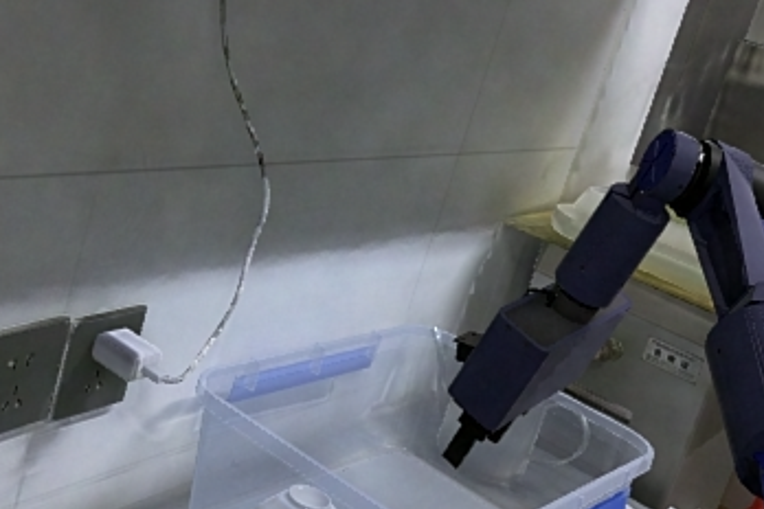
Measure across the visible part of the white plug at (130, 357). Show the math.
Actual span ≈ 6.2 cm
Edges: (98, 335), (162, 378)
Apparent span = √((162 − 98)² + (378 − 335)²) = 77 px
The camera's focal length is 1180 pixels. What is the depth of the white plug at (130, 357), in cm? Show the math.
Depth = focal length × actual span ÷ apparent span = 1180 × 6.2 ÷ 77 = 95.0 cm
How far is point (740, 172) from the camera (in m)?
0.81
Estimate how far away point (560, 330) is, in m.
0.86
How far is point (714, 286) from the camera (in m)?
0.75
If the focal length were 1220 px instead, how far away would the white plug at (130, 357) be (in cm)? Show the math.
Depth = focal length × actual span ÷ apparent span = 1220 × 6.2 ÷ 77 = 98.2 cm
